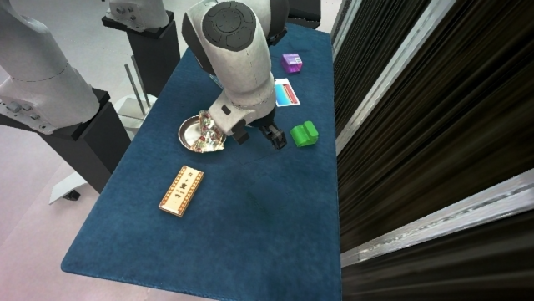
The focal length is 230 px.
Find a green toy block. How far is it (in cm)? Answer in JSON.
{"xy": [299, 135], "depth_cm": 73.1}
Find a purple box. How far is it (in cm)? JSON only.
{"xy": [294, 65], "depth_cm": 91.1}
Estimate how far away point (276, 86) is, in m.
0.873
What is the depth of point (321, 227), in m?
0.606
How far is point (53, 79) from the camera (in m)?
0.524
